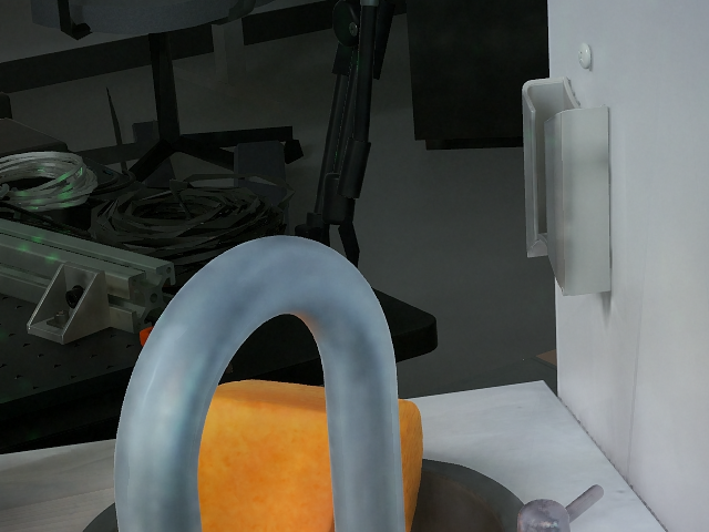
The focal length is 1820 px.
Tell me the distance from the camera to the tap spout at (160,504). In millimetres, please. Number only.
418
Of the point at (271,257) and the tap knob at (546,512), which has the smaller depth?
point at (271,257)
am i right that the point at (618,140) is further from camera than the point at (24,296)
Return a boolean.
false
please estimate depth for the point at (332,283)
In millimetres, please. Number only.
456
